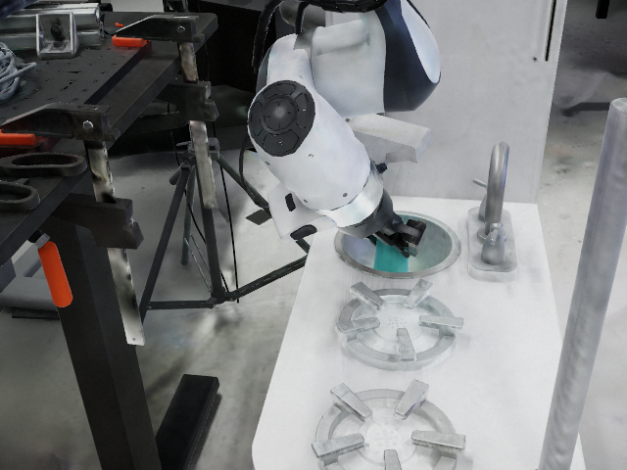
Q: Report the depth value at the faucet handle at pixel x=489, y=250. I need it in cm. Digits only.
A: 91.8
Q: How far apart, point to point, are the coiled grey cable at pixel x=7, y=72 and the black scissors at pixel x=73, y=162? I need it in cm. Digits only.
A: 19.2
Q: Measure how far pixel x=36, y=211 and the faucet handle at pixel x=489, y=250 are from each other. I need it in cm. Digits only.
A: 54.0
Q: distance from camera to the black scissors at pixel x=73, y=162? I need it in cm. Digits only.
A: 64.3
Q: Say the depth of the coiled grey cable at pixel x=7, y=72. I need it in cm. Digits only.
A: 76.6
Q: Depth estimate for pixel x=300, y=449, please. I need it in cm. Digits only.
A: 70.3
Q: Please report the distance between the lens and pixel x=379, y=138. I need it in cm. Digits only.
A: 84.9
Q: When you look at this picture and think about how far things are from the camera, which would you say is nearer, pixel x=108, y=445 or pixel x=36, y=211?
A: pixel x=36, y=211
